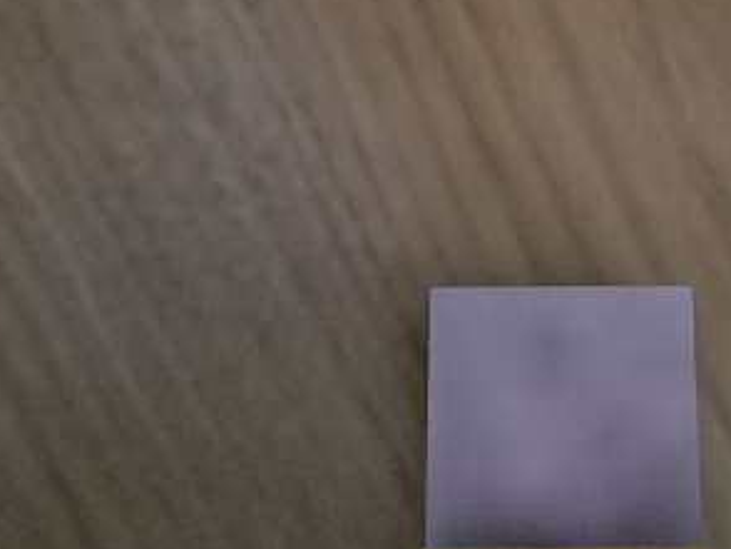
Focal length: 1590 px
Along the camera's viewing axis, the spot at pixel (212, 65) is 238mm out.
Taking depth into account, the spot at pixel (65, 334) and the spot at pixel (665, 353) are 88mm apart.
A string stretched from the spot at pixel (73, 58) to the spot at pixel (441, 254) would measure 64mm.
